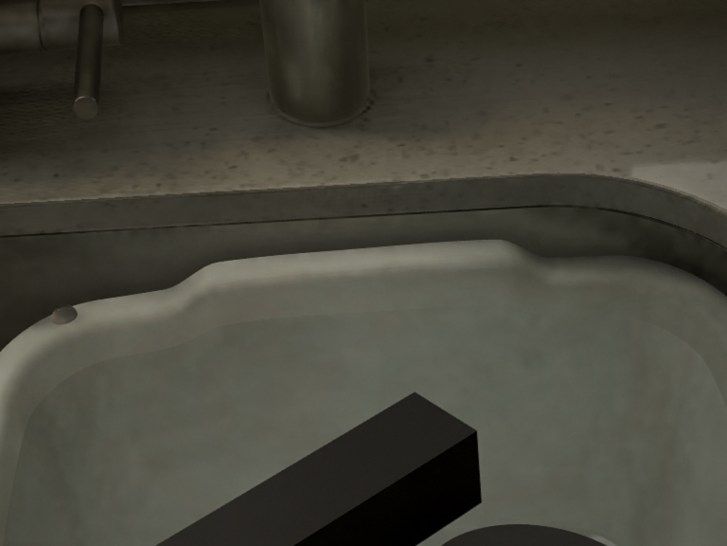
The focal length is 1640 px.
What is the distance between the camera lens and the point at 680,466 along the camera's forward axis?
0.70 metres

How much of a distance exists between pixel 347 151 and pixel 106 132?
102 millimetres

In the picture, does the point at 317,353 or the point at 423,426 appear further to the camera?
the point at 317,353

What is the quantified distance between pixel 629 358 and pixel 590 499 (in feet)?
0.31

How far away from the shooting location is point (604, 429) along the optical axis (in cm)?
72.5

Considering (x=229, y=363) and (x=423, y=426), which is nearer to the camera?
(x=423, y=426)

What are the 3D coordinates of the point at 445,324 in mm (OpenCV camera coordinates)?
(34, 21, 679)

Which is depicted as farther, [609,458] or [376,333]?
[609,458]

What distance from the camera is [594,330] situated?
0.69 metres

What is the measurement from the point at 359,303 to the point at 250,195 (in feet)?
0.21

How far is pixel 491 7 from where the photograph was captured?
0.73 metres

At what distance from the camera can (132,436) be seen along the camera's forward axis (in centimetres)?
70.2

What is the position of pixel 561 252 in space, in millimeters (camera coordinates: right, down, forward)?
(83, -9, 687)

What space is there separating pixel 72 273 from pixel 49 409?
58mm

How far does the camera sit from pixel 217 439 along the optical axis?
2.342 ft

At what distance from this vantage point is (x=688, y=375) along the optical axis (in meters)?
0.67

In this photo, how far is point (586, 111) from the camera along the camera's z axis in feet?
2.24
